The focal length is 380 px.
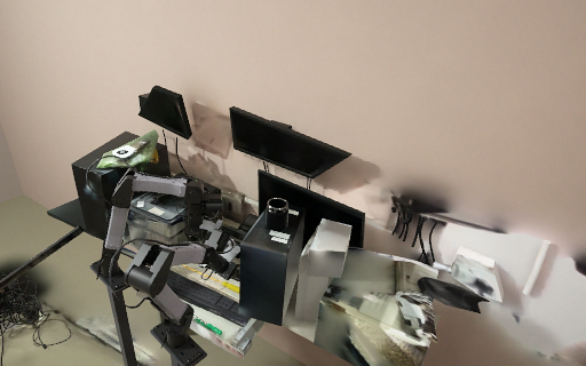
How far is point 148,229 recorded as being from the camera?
157.9 centimetres

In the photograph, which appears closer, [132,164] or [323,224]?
[323,224]

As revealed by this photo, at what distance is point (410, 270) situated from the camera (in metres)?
1.338

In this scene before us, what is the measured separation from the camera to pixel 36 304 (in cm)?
232.0

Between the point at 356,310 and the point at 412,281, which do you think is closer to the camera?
the point at 356,310

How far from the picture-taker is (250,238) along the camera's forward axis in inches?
49.09

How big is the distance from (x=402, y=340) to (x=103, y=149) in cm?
146.9

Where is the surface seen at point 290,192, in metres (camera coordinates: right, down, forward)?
(-0.012, 0.040, 1.531)

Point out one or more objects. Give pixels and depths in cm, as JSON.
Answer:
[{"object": "black computer tower", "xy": [269, 263], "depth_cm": 122.0}, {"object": "light grey box", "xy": [327, 261], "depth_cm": 122.9}, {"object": "green bag", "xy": [152, 136], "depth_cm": 176.2}, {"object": "open black jar", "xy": [275, 214], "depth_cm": 125.8}]

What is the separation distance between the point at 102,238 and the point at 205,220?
557 mm

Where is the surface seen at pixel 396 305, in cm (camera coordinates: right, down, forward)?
(32.6, 38.8, 118.5)

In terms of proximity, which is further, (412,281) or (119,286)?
(119,286)

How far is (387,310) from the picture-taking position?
1165mm

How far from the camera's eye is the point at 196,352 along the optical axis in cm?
121.5

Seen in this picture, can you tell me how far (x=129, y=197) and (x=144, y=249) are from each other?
1.189ft

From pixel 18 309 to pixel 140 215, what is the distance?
1387mm

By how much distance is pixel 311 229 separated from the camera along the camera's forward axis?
5.097 ft

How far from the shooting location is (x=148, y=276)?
985 millimetres
